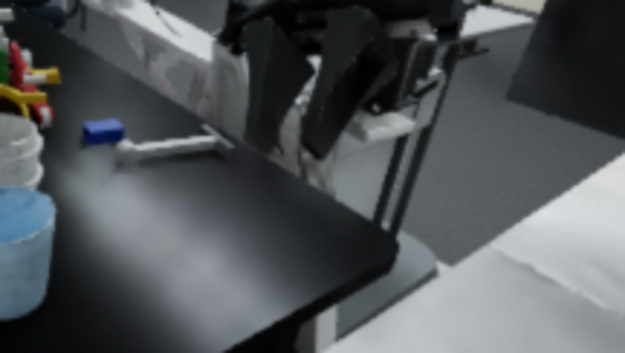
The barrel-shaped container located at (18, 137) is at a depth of 0.501 m.
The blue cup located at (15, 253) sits 0.331 m from the camera.
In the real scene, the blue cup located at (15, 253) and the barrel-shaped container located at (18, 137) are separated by 0.220 m, point to point.
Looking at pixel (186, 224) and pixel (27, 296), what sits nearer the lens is pixel (27, 296).
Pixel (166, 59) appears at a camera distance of 1.025 m.
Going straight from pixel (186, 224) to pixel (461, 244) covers 1.526 m.
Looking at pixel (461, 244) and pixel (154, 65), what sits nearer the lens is pixel (154, 65).
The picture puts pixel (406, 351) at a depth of 0.380 m.
